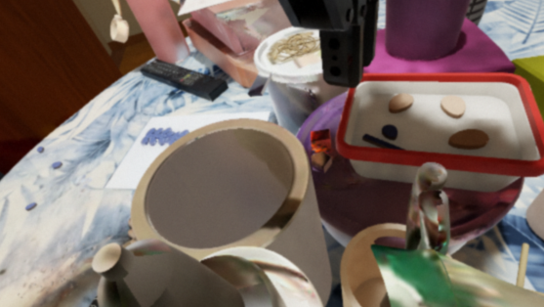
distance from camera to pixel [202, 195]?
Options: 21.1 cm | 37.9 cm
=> 21.1 cm
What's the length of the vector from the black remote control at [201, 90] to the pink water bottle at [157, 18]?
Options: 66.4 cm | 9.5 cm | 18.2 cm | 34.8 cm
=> 18.2 cm
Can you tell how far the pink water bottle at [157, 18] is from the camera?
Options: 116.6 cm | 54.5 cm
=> 54.5 cm
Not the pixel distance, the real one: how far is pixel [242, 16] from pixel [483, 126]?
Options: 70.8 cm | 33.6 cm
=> 33.6 cm
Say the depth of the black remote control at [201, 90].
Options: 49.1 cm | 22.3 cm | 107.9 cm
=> 49.1 cm
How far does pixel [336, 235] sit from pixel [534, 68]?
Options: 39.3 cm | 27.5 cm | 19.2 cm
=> 27.5 cm
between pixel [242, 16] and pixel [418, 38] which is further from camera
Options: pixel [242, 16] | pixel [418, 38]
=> pixel [242, 16]
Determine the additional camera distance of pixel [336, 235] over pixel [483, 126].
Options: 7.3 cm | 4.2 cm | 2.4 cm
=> 4.2 cm
